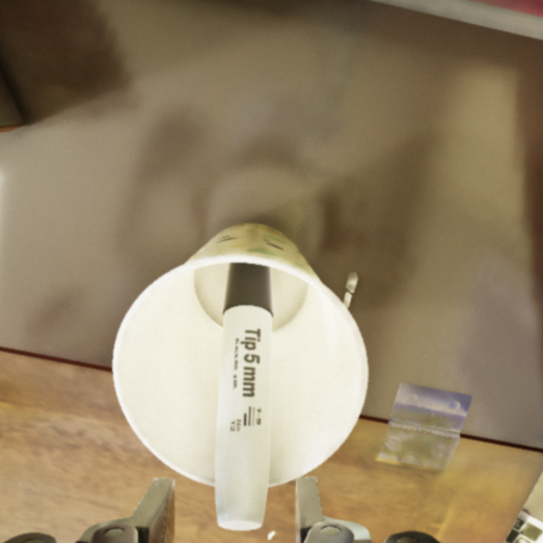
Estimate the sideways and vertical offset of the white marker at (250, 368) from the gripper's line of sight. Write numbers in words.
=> Three millimetres to the right, then forty-one millimetres up.
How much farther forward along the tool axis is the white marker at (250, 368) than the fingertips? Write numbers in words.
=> Twenty-eight millimetres.
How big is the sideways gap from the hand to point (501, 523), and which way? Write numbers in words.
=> One hundred fifty-nine millimetres to the right.
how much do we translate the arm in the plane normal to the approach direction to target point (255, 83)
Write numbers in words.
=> Three millimetres to the right, then one hundred seventy-one millimetres up.
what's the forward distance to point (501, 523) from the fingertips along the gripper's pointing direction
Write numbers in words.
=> One hundred sixty-six millimetres.
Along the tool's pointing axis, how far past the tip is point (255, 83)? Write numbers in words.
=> Seventy-four millimetres.
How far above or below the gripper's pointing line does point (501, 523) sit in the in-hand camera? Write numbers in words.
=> Eighty-seven millimetres down.
